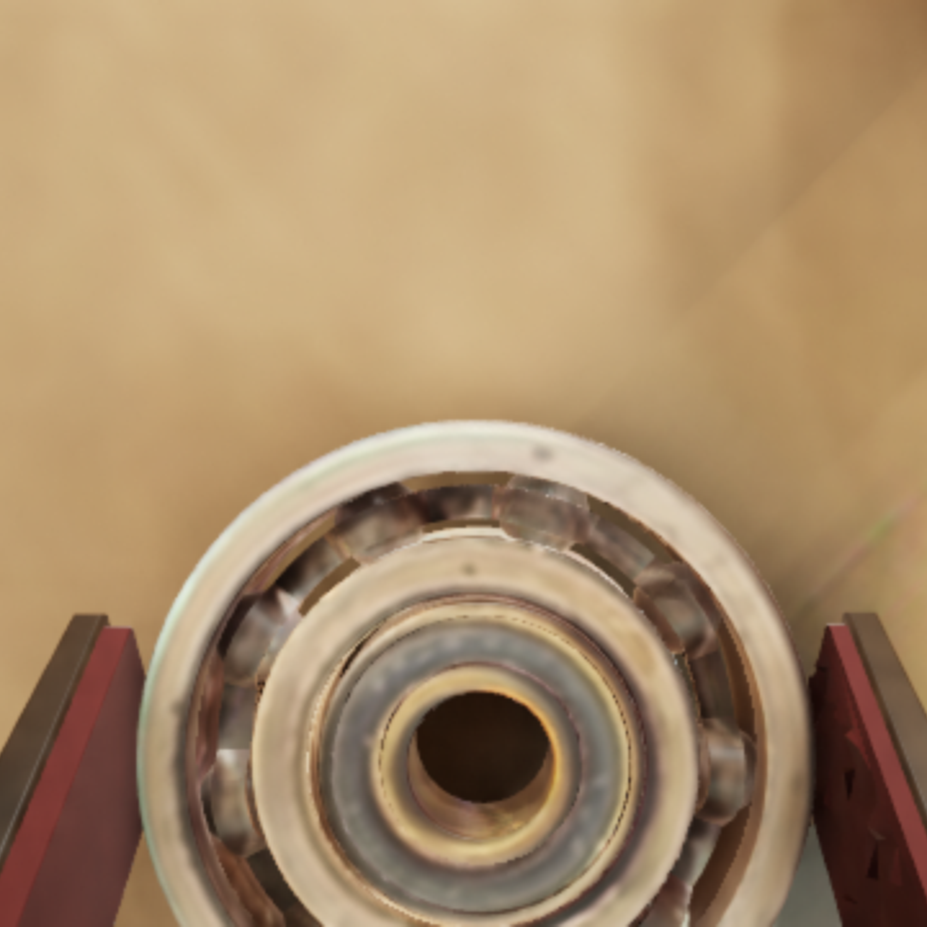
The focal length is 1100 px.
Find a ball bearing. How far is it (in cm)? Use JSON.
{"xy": [709, 853], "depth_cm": 12.6}
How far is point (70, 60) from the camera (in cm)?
15.2
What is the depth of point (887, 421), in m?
0.15
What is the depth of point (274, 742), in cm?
11.9
